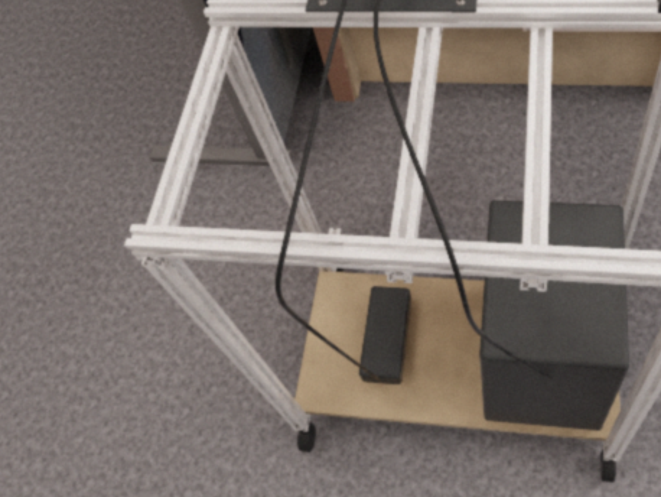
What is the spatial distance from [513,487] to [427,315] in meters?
0.273

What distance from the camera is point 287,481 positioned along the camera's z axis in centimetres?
115.3

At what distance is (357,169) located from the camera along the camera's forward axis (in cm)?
139.0

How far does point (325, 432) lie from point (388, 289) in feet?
0.802

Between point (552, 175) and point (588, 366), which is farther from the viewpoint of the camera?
point (552, 175)

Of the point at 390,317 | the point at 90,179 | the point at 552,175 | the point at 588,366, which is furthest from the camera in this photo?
the point at 90,179

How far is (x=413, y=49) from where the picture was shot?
1.377 m

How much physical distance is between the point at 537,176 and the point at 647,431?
2.115ft

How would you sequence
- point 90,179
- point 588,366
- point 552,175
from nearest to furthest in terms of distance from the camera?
1. point 588,366
2. point 552,175
3. point 90,179

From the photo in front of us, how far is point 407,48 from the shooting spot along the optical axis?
1.376m

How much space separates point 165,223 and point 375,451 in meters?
0.632

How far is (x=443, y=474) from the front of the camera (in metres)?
1.110

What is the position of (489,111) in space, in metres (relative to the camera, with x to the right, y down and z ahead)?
(0.304, -0.260, 1.392)

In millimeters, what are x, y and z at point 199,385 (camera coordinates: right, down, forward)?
(-209, 219, 1254)

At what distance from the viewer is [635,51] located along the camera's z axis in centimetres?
127.6

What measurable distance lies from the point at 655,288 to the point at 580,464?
1.017ft

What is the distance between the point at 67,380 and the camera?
130.6 centimetres

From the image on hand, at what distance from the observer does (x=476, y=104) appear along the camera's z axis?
1.406m

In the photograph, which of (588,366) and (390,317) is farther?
(390,317)

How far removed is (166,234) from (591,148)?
3.061 feet

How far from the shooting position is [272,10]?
715 mm

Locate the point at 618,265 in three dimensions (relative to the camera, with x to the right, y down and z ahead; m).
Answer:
(0.209, 0.012, 0.528)

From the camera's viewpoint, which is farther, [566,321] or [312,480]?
[312,480]
